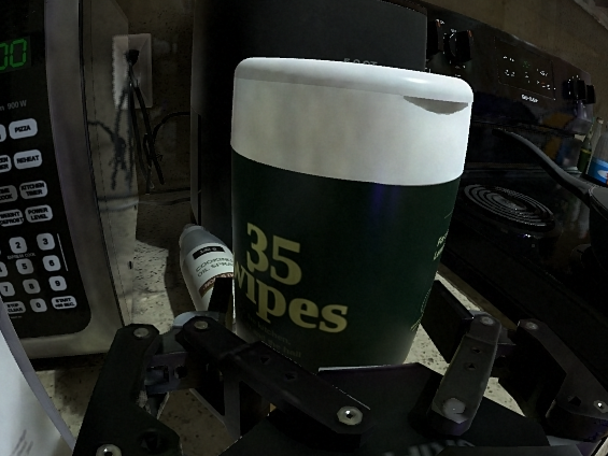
Question: Would you say pixel x=240, y=300 is behind pixel x=79, y=404, depth-wise, from the camera's view? True or false?
Answer: false

Question: Would you say pixel x=322, y=34 is behind pixel x=105, y=73, depth-wise, from the camera's view? True or false?
Answer: true

Question: Would you say pixel x=210, y=72 is behind pixel x=0, y=399, depth-wise, from the camera's view? True or false?
Answer: true

Question: 140 millimeters: is pixel x=0, y=402 farther than that from the camera? True or false?
Answer: false

Question: Please determine how far apart pixel x=322, y=34 and pixel x=0, y=402 are. In millimetres, please.
Answer: 321

Question: Give an estimate of the distance between pixel x=79, y=404 and pixel x=105, y=73. In millimetres, please.
Answer: 245

Question: Could you work out the distance between pixel x=210, y=72 and pixel x=0, y=399? In millimetres, please.
Answer: 318

